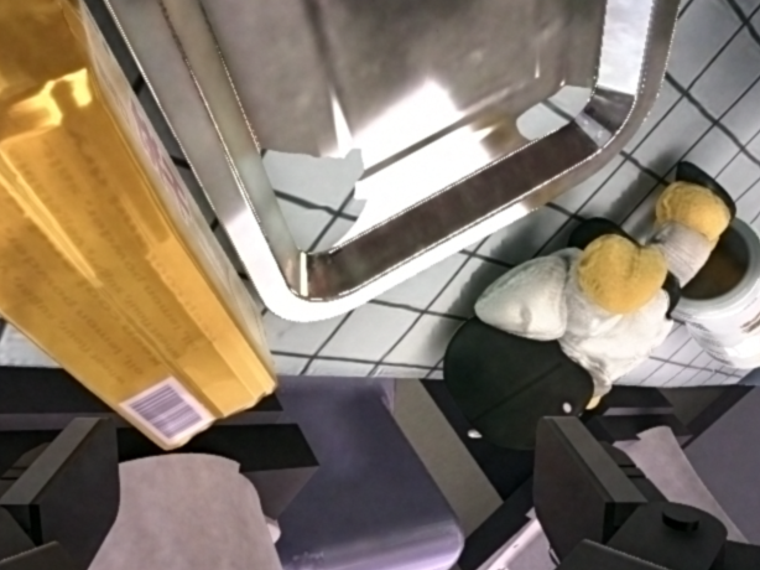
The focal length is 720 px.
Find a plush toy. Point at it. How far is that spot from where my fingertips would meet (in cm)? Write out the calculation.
Where the fingertips would meet: at (328, 448), depth: about 15.3 cm
Plush toy: at (571, 343), depth: about 33.9 cm
Ahead = object depth - fingertip depth = 33.9 - 15.3 = 18.6 cm
Right of the fingertips: about 11.0 cm
Down from the fingertips: about -0.9 cm
Total distance = sqrt(ahead^2 + right^2 + down^2) = sqrt(18.6^2 + 11.0^2 + (-0.9)^2) = 21.6 cm
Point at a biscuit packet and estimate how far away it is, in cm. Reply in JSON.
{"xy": [46, 154], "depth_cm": 14.9}
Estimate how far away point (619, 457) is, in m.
0.133
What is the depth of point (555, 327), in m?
0.326
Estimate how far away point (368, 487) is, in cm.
57.4
